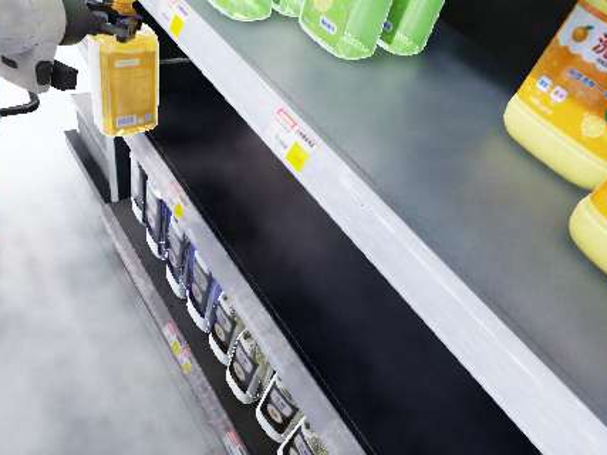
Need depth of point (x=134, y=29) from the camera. 61.4cm
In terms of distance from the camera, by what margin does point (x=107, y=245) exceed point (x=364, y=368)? 56.9cm
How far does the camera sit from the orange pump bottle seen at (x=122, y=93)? 70.7cm
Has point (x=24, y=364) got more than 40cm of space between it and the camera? yes
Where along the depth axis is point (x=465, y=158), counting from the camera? 46.6cm
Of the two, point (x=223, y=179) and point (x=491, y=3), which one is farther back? point (x=223, y=179)
